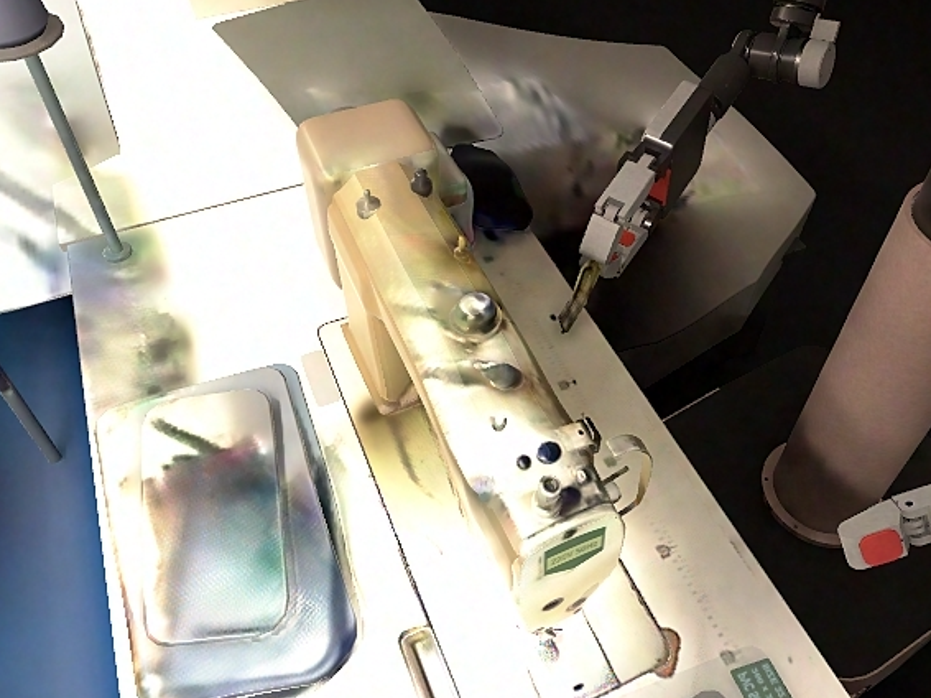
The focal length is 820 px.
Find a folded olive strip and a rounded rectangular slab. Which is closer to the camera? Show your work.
Folded olive strip: at (586, 285), depth ~ 93.4 cm
Rounded rectangular slab: at (204, 672), depth ~ 64.2 cm
Compare the depths: 64.2 < 93.4
Closer to the camera: rounded rectangular slab
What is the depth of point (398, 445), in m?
0.83
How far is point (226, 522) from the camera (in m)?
0.73
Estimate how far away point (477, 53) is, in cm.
147.6
